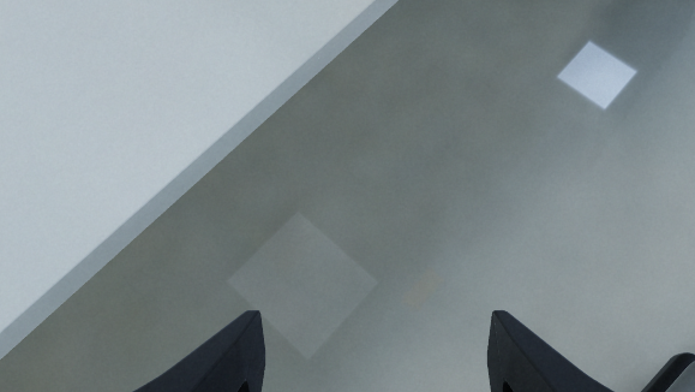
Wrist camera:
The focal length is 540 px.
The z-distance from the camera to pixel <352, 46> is 1.3 metres.
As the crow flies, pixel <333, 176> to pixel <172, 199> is 0.8 metres.
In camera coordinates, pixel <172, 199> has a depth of 0.4 metres.
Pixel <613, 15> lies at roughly 1.3 metres from the camera.
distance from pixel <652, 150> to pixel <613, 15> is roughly 0.4 metres
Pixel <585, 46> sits 1.3 metres from the camera.
